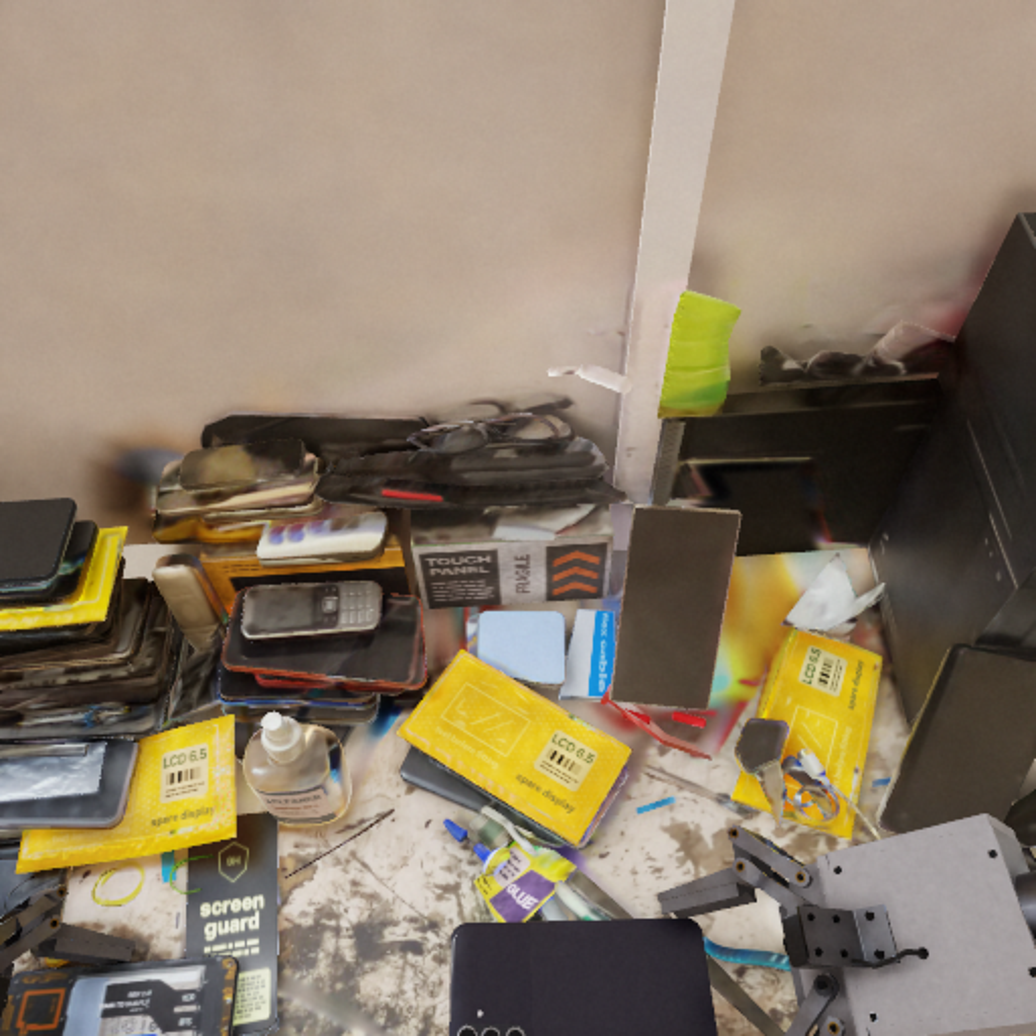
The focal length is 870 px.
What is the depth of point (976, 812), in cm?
63.3
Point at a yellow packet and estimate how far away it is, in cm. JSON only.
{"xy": [514, 727], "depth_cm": 68.4}
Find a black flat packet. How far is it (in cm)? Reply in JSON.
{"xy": [235, 911], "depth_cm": 62.8}
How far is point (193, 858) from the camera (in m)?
0.651
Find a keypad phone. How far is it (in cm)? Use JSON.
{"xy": [288, 622], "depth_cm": 69.2}
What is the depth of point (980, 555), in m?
0.596
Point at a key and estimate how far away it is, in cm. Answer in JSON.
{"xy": [755, 751], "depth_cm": 67.8}
